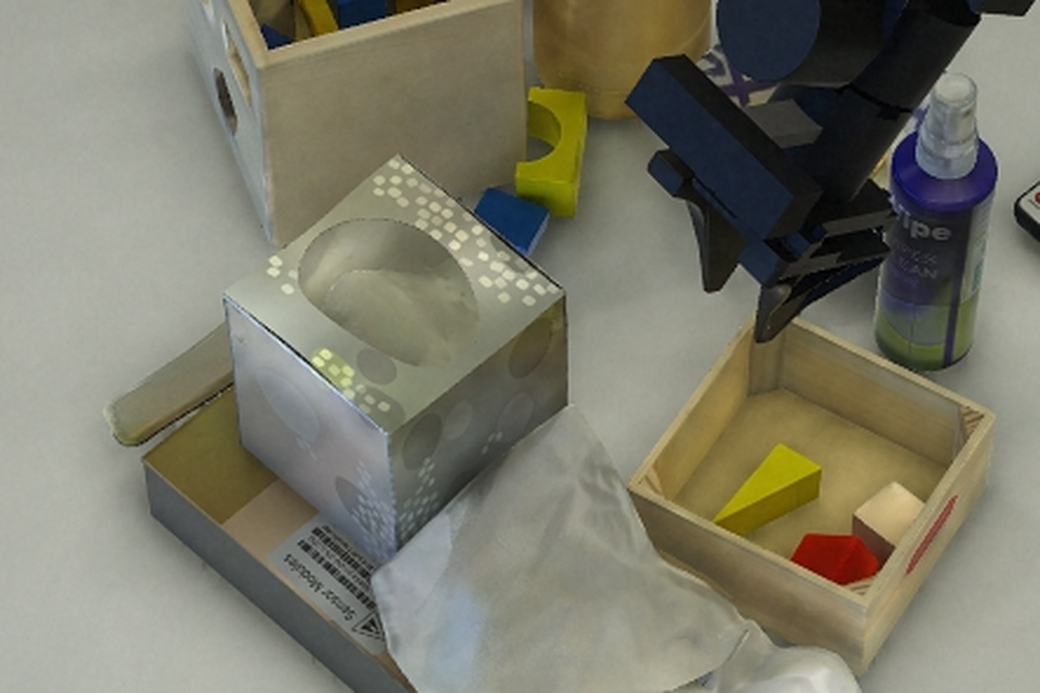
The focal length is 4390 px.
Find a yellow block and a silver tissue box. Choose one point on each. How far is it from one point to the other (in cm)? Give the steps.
Yellow block: pixel (757, 503), depth ≈ 211.7 cm
Silver tissue box: pixel (414, 377), depth ≈ 196.7 cm
Gap across the image ≈ 16.5 cm
Depth gap = 211.7 − 196.7 = 15.0 cm
Total distance = √(gap across the image² + depth gap²) = √(16.5² + 15.0²) = 22.3 cm
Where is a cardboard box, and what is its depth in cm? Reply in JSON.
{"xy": [250, 517], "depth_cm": 208.0}
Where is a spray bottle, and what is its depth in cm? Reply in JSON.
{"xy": [949, 271], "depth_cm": 212.8}
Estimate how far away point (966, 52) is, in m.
2.316
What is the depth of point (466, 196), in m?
2.255
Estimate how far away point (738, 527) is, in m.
2.125
